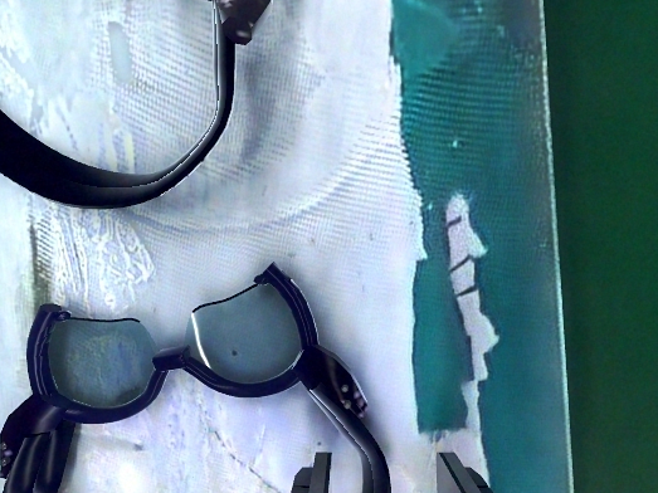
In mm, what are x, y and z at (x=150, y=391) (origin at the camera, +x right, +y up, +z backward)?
(-77, -63, -133)

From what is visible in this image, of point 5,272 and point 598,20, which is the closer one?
point 598,20

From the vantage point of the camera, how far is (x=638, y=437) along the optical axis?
0.410ft

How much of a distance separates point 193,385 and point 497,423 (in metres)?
0.137

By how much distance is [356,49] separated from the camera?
125 mm

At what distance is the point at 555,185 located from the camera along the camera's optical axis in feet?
0.402

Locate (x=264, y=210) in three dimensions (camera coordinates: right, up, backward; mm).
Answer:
(-28, 16, -132)

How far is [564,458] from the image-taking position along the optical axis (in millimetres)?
127

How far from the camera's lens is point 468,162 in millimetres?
124

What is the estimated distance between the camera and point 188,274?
0.448 feet

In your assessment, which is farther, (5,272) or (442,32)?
(5,272)

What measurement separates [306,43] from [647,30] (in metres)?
0.147

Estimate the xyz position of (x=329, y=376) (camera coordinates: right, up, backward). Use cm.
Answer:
(0.0, -5.2, -11.9)

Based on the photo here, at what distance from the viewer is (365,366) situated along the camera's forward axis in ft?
0.433

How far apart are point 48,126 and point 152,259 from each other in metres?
0.077

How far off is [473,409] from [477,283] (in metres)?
0.056

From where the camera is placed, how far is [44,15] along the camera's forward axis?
0.136 meters

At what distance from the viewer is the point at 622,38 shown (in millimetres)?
117

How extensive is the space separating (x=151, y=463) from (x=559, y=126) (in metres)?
0.238

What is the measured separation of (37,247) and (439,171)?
0.186m
